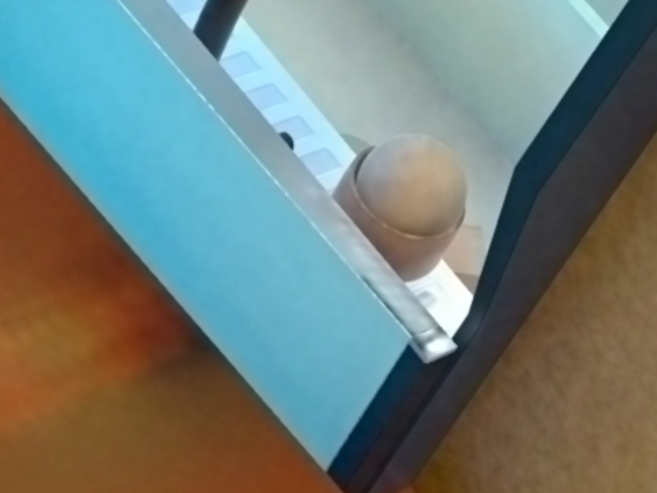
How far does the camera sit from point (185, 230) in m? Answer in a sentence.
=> The camera is 1.027 meters from point (185, 230).
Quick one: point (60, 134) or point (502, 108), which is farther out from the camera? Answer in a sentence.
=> My answer is point (502, 108).
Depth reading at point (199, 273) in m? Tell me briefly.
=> Approximately 1.029 meters.
